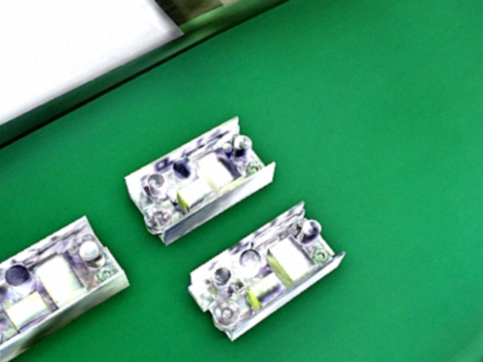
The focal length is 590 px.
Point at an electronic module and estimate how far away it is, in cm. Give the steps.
Position in the image: (68, 288)
Endpoints: (17, 254), (62, 326)
Apparent span = sqrt((62 - 17)^2 + (326 - 254)^2) = 85 px
Real span ≈ 5.8 cm
Distance = focal length * real span / apparent span = 590 * 5.8 / 85 = 40.3 cm
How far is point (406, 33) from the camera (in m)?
0.557
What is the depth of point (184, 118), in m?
0.487
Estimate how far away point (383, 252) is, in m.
0.464
